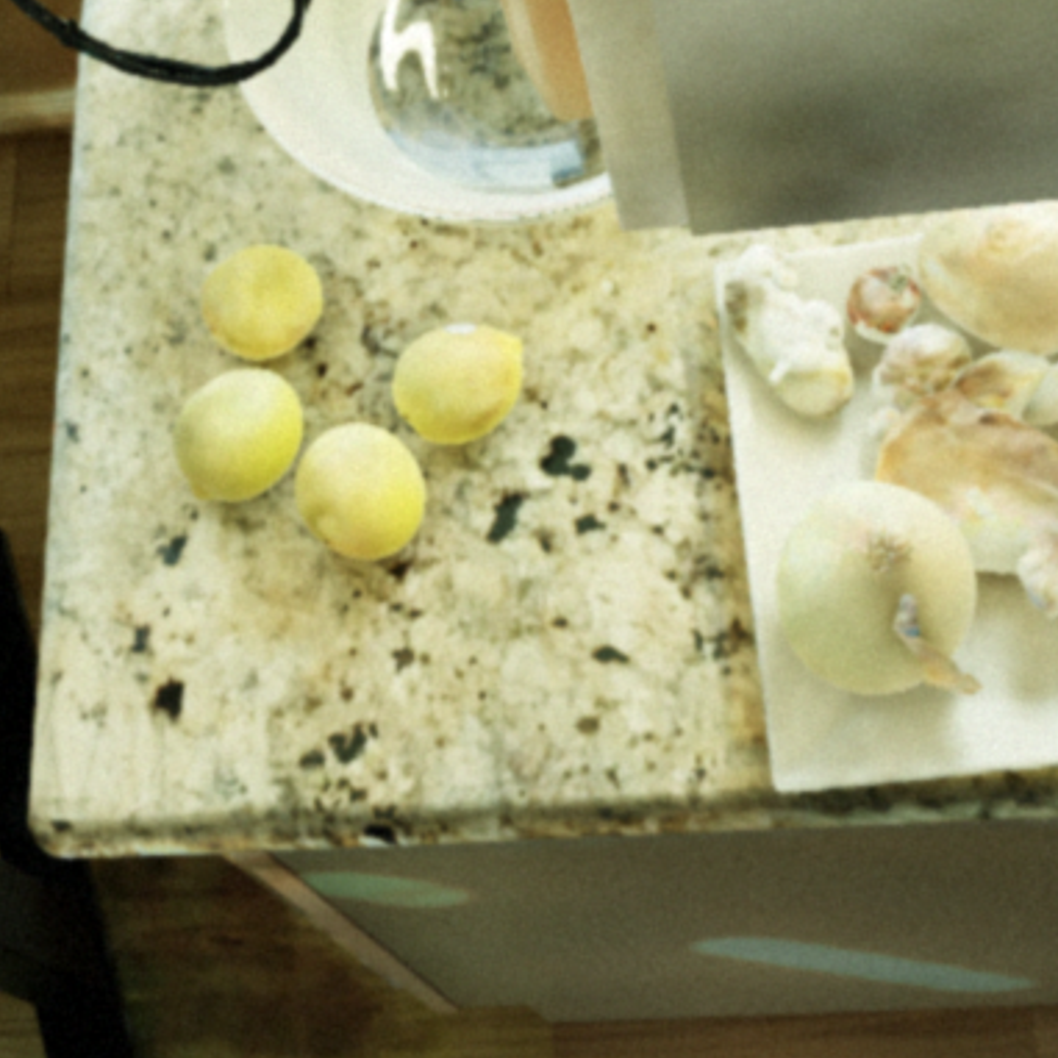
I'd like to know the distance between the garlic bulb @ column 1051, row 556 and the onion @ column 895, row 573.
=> Approx. 3.4 in.
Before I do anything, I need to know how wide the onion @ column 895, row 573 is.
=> Approx. 3.4 in.
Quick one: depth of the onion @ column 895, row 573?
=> Approx. 35.0 in.
